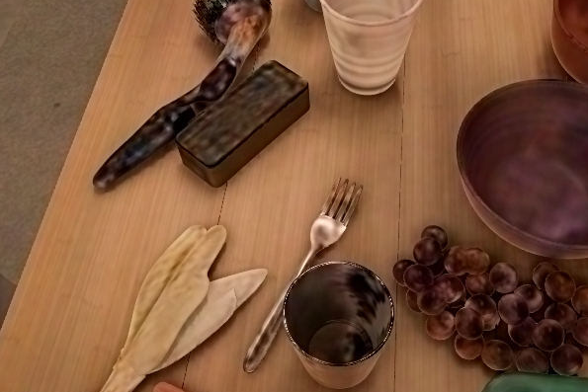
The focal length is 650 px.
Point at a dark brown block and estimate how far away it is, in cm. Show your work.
Location: (268, 91)
Opposite edges: (189, 168), (297, 75)
Size in pixels = sqrt((297 - 189)^2 + (168 - 75)^2) = 143 px
True size ≈ 12.7 cm
Distance = focal length * true size / size in pixels = 650 * 12.7 / 143 = 57.7 cm
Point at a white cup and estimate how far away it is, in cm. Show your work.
Location: (371, 53)
Opposite edges: (322, 7), (410, 37)
Size in pixels = sqrt((410 - 322)^2 + (37 - 7)^2) = 93 px
True size ≈ 8.0 cm
Distance = focal length * true size / size in pixels = 650 * 8.0 / 93 = 55.9 cm
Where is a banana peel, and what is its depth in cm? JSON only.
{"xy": [161, 316], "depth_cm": 47.0}
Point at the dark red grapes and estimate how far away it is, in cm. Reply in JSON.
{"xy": [427, 255], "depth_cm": 47.5}
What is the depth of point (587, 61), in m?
0.554
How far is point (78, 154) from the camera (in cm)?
58.9
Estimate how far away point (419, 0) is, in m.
0.525
